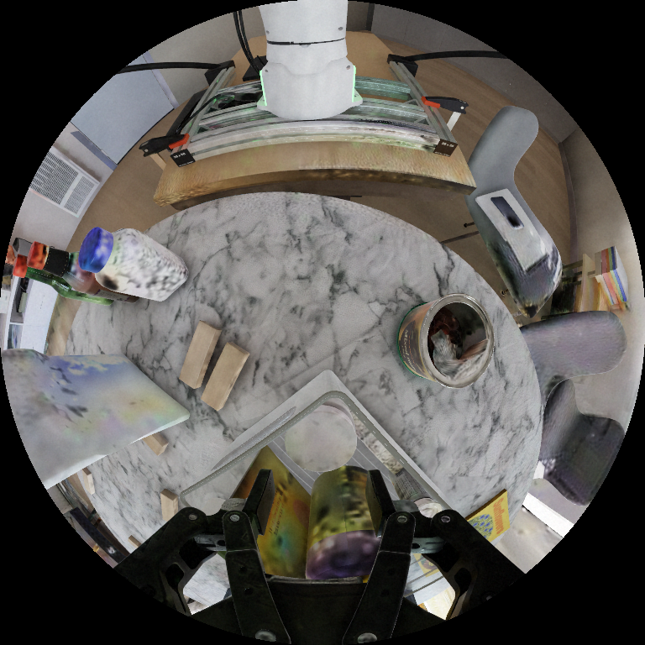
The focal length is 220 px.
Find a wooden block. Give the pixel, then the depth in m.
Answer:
(199, 343), 0.219 m

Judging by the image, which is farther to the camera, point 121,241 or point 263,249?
point 263,249

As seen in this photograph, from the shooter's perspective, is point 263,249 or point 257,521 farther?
point 263,249

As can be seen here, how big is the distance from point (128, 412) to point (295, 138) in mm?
435

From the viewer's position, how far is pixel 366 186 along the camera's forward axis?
1.122ft

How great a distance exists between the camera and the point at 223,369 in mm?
217

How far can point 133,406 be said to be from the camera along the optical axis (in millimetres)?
162

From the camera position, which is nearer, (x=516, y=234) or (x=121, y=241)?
(x=121, y=241)

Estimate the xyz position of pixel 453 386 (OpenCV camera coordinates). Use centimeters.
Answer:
(11.4, 5.6, 16.6)

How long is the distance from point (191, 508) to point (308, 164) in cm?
39.3

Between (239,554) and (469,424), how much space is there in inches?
11.56

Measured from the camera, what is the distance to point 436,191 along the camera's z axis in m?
0.333

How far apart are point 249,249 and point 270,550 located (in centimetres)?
29.4

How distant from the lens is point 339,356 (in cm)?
23.4

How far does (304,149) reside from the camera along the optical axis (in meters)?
0.284

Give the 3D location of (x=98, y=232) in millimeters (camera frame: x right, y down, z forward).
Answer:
(-183, -74, 105)

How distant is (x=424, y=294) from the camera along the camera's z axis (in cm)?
23.9

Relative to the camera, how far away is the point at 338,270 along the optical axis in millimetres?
241
